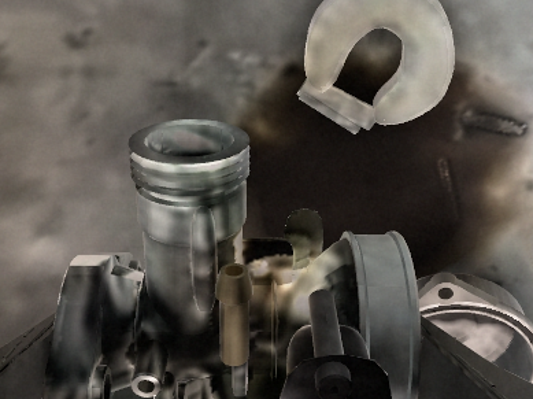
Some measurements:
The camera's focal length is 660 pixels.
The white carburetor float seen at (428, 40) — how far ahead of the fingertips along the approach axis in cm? 5.8
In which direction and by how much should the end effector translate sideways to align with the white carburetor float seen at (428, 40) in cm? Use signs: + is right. 4.8
